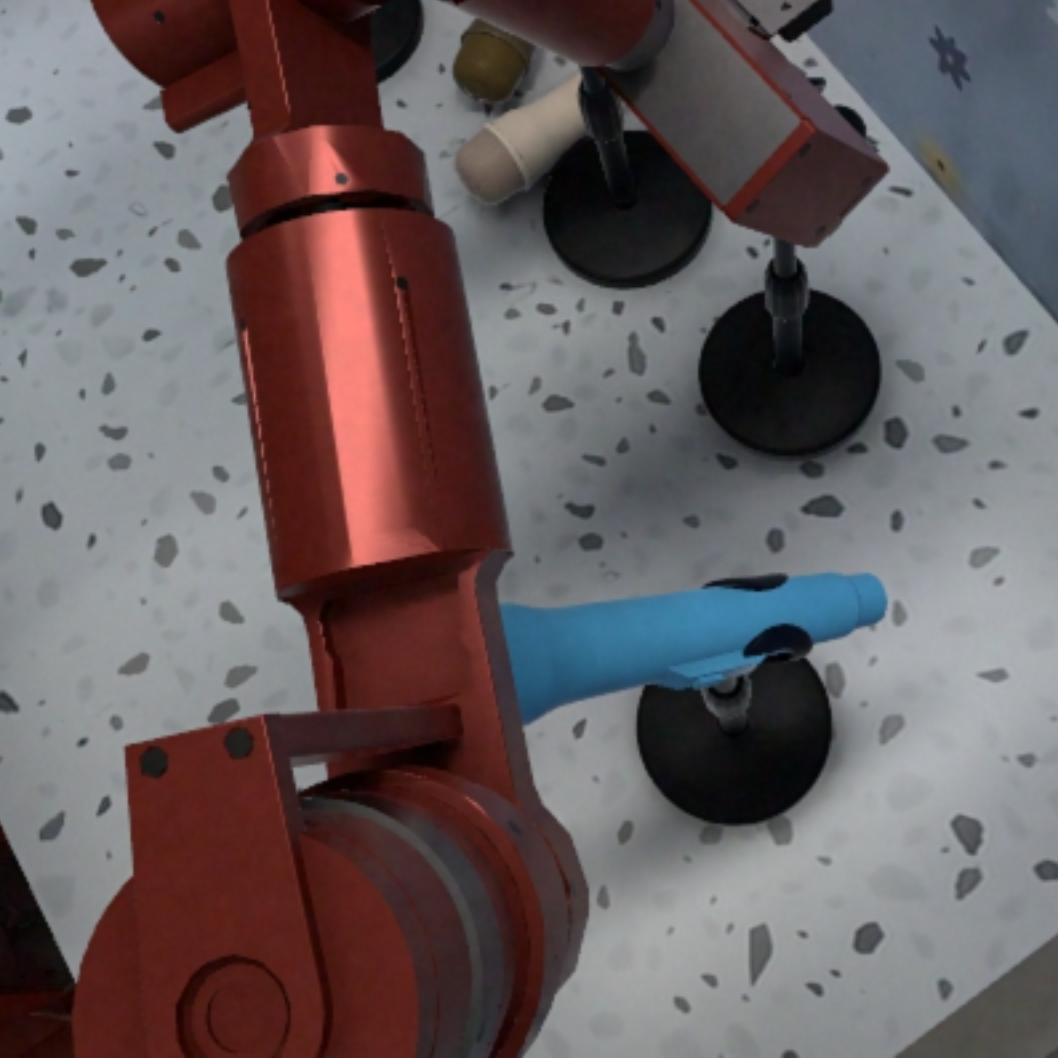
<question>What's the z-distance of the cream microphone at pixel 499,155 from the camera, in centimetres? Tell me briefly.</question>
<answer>I'd say 94.1cm.</answer>
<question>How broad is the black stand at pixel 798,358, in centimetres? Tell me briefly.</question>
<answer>Close to 11.2cm.</answer>
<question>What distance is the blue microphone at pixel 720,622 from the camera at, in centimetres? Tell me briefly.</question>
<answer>57.6cm or so.</answer>
